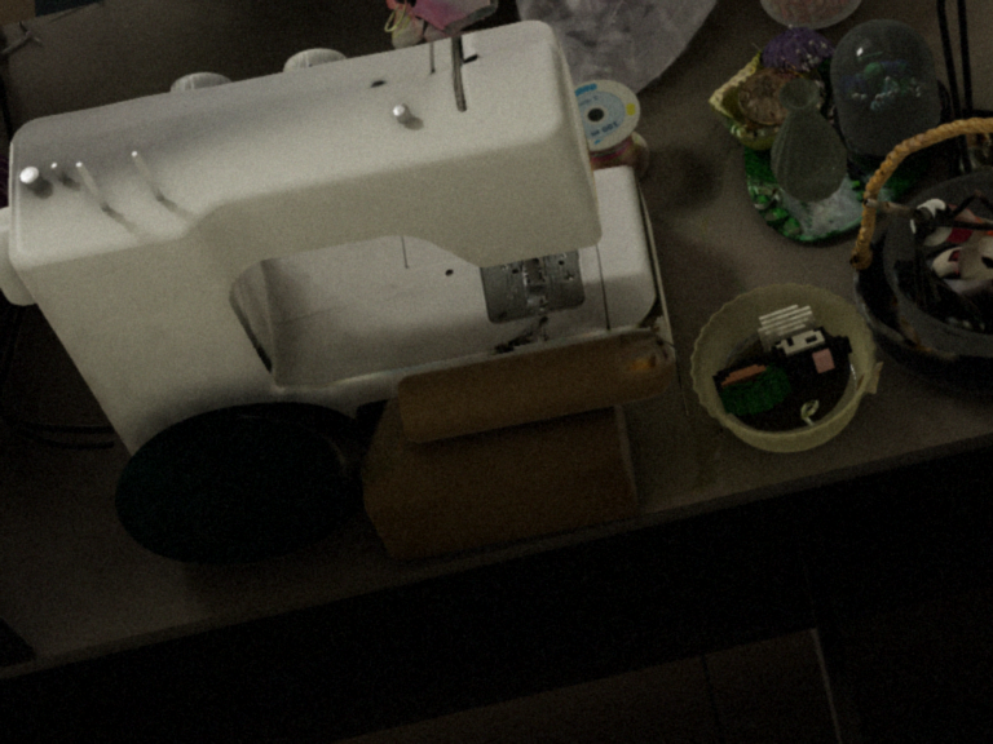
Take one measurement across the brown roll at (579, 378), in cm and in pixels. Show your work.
True size ≈ 18.7 cm
Edge pixels: (398, 397), (678, 368)
Apparent size = √((678 - 398)² + (397 - 368)²) = 281 px
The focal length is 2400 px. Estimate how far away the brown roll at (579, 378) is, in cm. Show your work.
Distance = focal length × true size / apparent size = 2400 × 18.7 / 281 = 159.7 cm
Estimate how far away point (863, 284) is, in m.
1.695
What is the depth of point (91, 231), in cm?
149.7
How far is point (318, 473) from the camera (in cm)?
160.9
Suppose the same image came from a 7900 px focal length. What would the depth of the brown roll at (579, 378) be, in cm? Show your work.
Distance = focal length × true size / apparent size = 7900 × 18.7 / 281 = 525.7 cm
